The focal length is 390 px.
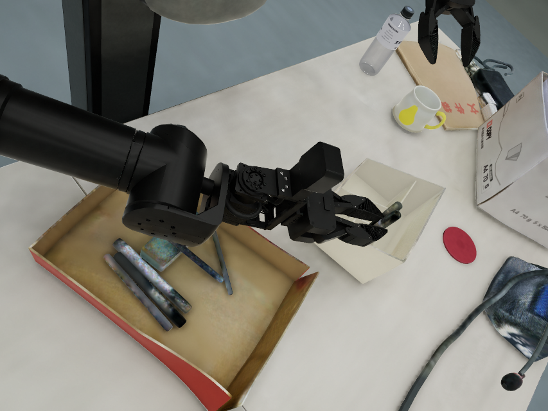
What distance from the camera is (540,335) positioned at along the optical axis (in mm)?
745

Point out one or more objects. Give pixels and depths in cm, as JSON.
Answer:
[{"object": "conference microphone", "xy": [530, 304], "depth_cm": 79.3}, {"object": "white cup", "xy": [413, 112], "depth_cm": 96.9}, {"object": "thick dark cable", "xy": [405, 404], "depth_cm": 63.0}, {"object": "marker", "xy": [182, 303], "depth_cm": 58.0}]

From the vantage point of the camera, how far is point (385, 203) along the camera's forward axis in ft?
2.806

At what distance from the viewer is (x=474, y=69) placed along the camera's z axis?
1315 mm

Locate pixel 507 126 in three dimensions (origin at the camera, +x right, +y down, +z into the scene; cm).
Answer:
(60.1, -20.4, 98.4)

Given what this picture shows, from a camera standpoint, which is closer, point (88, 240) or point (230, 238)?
point (88, 240)

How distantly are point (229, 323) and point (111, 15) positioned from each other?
0.557m

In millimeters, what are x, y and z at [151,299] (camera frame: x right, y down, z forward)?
(-181, 139, 582)

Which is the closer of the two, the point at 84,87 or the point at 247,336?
the point at 247,336

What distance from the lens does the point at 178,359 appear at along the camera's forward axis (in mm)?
507

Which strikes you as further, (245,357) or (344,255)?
(344,255)

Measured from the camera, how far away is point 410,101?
96.9 centimetres

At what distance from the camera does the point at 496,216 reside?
37.36 inches

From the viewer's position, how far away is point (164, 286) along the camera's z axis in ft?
1.912

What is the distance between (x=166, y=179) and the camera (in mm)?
432

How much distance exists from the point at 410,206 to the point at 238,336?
0.464 m

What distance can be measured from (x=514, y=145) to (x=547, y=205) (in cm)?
15.8

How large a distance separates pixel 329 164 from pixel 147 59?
22.50 inches
